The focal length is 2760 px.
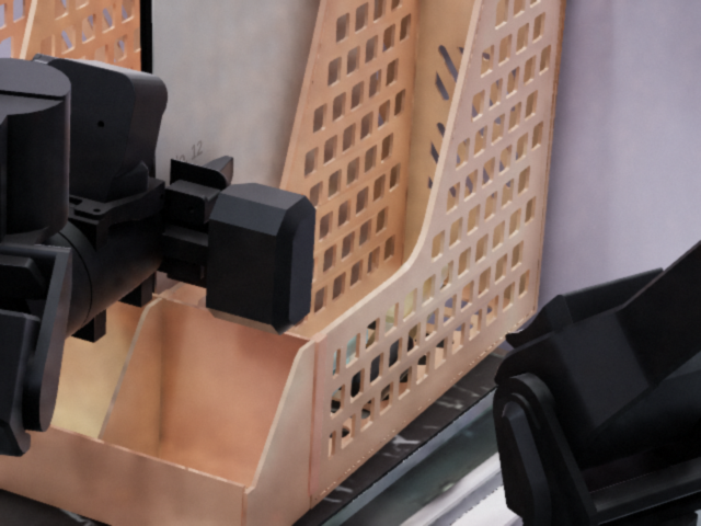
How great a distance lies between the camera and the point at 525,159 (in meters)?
1.442

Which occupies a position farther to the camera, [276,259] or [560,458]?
[276,259]

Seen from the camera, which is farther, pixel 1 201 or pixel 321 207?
pixel 321 207

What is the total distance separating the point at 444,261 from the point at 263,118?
0.115 meters

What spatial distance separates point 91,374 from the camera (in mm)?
1327

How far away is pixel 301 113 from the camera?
1376 mm

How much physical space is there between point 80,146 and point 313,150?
0.247m

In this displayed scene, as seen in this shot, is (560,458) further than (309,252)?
No

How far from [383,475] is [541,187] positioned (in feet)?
0.708

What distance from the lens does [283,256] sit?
47.45 inches

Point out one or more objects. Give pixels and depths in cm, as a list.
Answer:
- orange storage organizer (251, 404): 128.8 cm

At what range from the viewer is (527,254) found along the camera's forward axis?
1479 millimetres

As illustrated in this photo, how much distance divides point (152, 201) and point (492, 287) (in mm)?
283

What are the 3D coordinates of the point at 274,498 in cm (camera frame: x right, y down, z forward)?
(-3.5, 10.7, 125.8)

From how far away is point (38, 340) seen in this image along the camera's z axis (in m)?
1.099

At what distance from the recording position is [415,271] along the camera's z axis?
1347 mm

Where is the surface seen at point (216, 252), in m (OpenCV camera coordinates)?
(-0.059, -0.005, 1.217)

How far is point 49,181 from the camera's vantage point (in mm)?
1129
